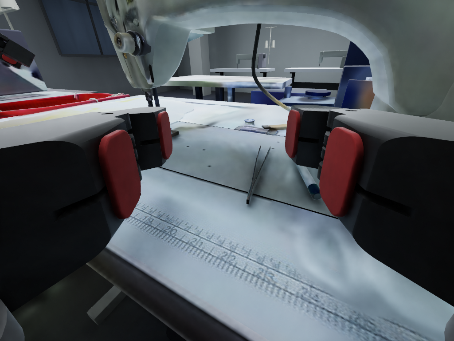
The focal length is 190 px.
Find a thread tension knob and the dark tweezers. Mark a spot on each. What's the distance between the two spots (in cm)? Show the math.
Thread tension knob: at (126, 40), depth ~ 21.4 cm
Dark tweezers: at (262, 168), depth ~ 21.6 cm
Gap in the image plane ~ 21.1 cm
Depth gap = 21.6 - 21.4 = 0.2 cm
Distance = sqrt(gap in the image plane**2 + depth gap**2) = sqrt(21.1**2 + 0.2**2) = 21.1 cm
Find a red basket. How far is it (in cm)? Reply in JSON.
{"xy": [43, 105], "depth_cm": 74.2}
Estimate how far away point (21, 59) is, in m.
0.51
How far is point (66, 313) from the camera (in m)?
0.76
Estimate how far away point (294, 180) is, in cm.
20.6
